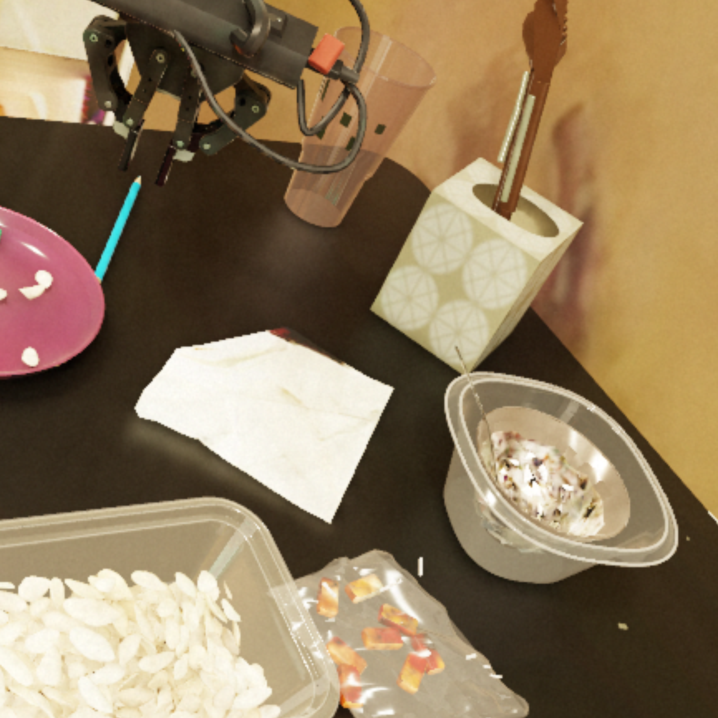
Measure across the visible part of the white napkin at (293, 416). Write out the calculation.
Real size ≈ 15.8 cm
Endpoints: (176, 350), (361, 455)
Size in pixels = √((361 − 176)² + (455 − 350)²) = 213 px
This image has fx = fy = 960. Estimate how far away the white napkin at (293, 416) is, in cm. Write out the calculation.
Depth = focal length × real size ÷ size in pixels = 960 × 15.8 ÷ 213 = 71.2 cm
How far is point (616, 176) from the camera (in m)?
0.898
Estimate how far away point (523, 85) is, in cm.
82.8
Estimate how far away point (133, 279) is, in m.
0.768
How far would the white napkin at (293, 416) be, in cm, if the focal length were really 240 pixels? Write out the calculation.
Depth = focal length × real size ÷ size in pixels = 240 × 15.8 ÷ 213 = 17.8 cm
